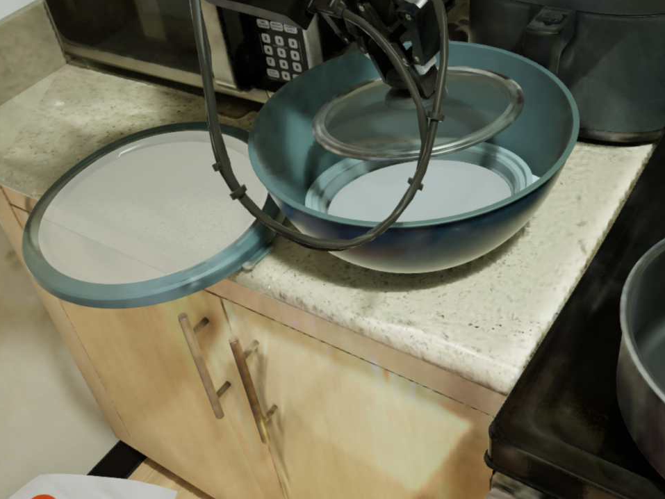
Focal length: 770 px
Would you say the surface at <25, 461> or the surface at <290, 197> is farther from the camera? The surface at <25, 461> lies farther out.
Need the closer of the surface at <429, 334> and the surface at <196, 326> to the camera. Should be the surface at <429, 334>.
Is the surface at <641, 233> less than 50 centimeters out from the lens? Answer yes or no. No
